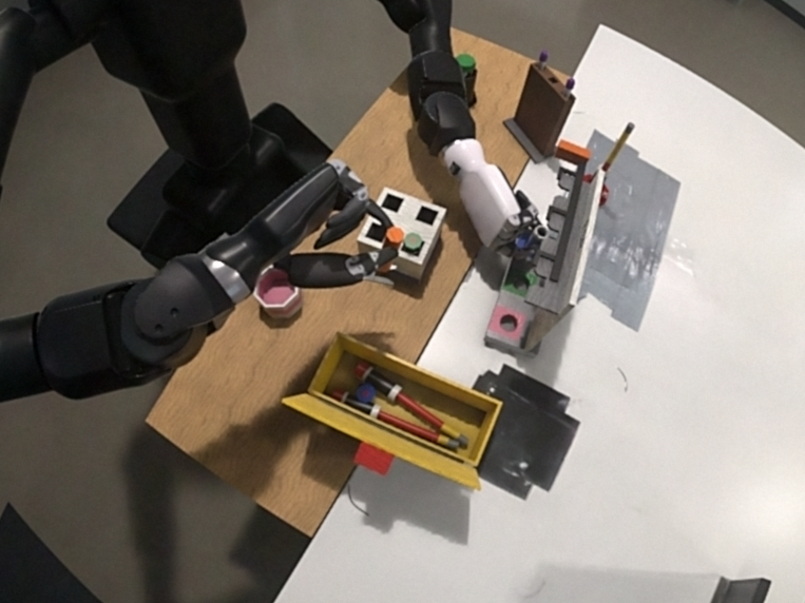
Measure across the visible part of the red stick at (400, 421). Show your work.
Physical size ≈ 17.0 cm
Edges: (332, 392), (457, 447)
Size in pixels = √((457 - 332)² + (447 - 392)²) = 137 px
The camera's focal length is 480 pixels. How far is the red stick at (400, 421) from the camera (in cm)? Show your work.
Depth = focal length · physical size / size in pixels = 480 · 17.0 / 137 = 59.6 cm
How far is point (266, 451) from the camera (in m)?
0.585
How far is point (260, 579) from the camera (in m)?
1.165
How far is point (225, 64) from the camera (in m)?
0.595
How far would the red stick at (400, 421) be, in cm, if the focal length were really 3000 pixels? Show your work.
Depth = focal length · physical size / size in pixels = 3000 · 17.0 / 137 = 372.3 cm
